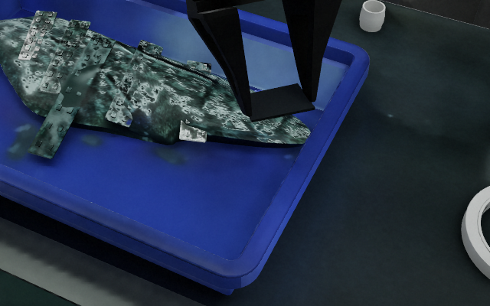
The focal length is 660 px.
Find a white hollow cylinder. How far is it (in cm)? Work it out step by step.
Pixel: (370, 16)
Endpoints: (360, 13), (384, 18)
Apparent span = √((384 - 360)² + (18 - 13)²) = 25 px
Physical span ≈ 2.3 cm
Depth = focal length · physical span / apparent span = 660 · 2.3 / 25 = 60.7 cm
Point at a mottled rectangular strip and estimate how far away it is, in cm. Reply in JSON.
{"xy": [42, 146], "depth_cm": 53.4}
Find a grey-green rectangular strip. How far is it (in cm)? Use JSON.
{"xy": [49, 80], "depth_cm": 57.2}
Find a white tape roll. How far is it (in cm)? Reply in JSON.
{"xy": [469, 240], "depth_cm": 48.1}
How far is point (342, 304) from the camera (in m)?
0.46
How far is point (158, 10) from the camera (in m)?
0.60
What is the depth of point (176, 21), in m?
0.59
